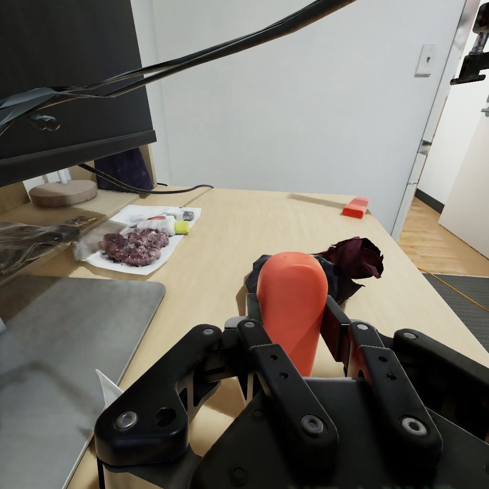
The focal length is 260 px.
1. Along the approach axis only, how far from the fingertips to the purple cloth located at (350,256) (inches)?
4.8 in
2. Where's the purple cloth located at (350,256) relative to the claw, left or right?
Right
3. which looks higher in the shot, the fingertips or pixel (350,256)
Pixel (350,256)
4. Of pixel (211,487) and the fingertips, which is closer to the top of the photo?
The fingertips
